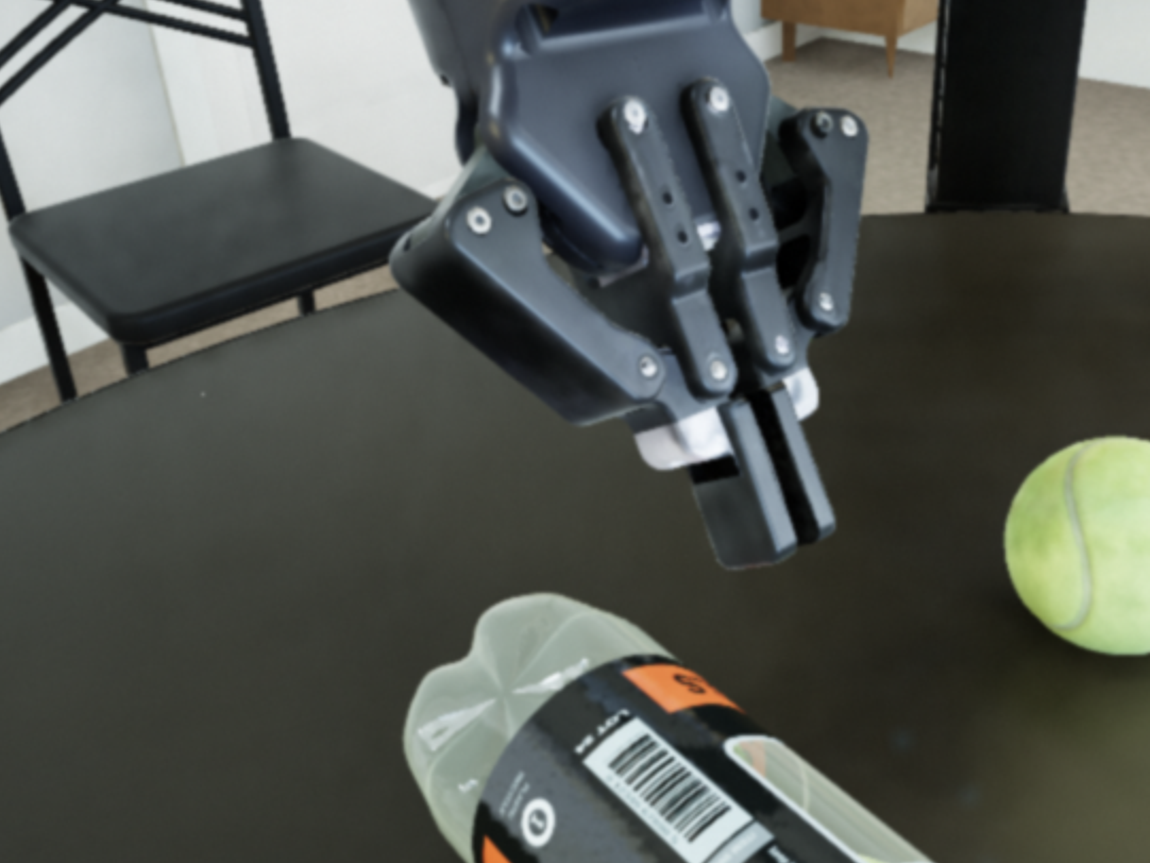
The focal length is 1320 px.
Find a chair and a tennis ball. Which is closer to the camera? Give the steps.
Chair: pixel (247, 258), depth ≈ 150.7 cm
Tennis ball: pixel (1074, 553), depth ≈ 38.2 cm
Compare the depths: 38.2 < 150.7
Closer: tennis ball
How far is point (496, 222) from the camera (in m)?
0.26
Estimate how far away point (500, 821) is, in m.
0.30
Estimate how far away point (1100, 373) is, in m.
0.56
